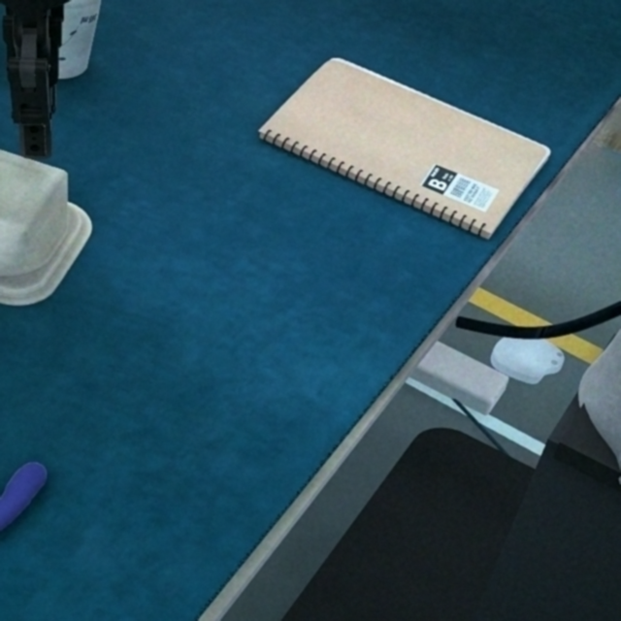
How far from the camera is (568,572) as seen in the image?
3.695ft

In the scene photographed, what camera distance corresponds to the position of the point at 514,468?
1.907 m

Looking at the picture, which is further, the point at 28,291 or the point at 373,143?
the point at 373,143

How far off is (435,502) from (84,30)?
0.812m

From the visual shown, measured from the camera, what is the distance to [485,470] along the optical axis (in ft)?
6.218

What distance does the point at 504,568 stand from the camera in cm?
115.5

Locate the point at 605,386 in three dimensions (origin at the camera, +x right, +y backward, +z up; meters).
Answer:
(0.203, -1.060, -0.052)

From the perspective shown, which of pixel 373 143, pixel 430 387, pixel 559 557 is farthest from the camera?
pixel 430 387

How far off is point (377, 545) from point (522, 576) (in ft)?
2.064

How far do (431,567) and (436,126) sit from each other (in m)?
0.633

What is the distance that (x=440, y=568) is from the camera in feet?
5.784

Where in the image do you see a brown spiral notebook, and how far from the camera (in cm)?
[344,118], 130.0 cm

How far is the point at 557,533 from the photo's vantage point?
43.74 inches

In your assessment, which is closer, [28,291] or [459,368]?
[28,291]

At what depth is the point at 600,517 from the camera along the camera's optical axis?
1.084 meters

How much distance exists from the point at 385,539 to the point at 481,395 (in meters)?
0.435

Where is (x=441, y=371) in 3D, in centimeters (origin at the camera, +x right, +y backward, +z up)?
(18.6, -218.4, -8.6)

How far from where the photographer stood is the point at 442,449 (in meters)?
1.908

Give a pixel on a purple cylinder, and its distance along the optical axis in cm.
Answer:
(15, 505), 91.6 cm
